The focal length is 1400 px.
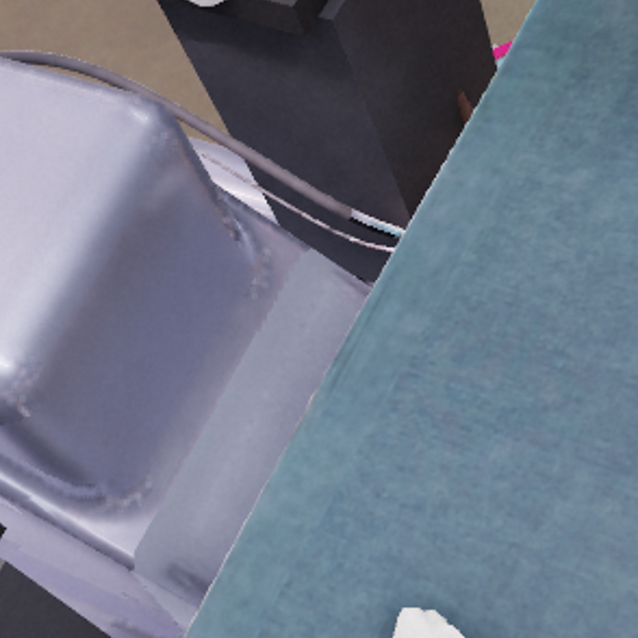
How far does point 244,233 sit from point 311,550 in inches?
12.11

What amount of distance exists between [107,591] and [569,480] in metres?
0.495

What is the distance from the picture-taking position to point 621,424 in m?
0.653

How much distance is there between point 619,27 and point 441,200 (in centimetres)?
13.7

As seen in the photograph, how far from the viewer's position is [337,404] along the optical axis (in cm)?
70.0

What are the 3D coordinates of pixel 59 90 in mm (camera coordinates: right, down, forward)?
(-149, -131, 819)

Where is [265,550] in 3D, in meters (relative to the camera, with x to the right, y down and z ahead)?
(-0.026, 0.112, 0.671)

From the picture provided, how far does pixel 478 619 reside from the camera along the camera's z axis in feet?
2.050

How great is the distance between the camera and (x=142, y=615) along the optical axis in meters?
1.037

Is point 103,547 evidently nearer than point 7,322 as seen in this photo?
No

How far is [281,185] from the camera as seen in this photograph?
1062 mm

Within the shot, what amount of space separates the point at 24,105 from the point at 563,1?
1.013ft

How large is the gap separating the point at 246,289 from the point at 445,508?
0.303 meters

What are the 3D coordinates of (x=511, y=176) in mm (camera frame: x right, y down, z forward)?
(100, -73, 738)

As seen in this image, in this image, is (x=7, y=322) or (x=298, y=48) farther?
(x=298, y=48)

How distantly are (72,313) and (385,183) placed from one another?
0.949 ft

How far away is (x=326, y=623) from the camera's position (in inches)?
25.34

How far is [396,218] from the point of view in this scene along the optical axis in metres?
1.012

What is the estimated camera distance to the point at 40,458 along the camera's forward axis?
2.644 ft

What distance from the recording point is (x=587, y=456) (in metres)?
0.649
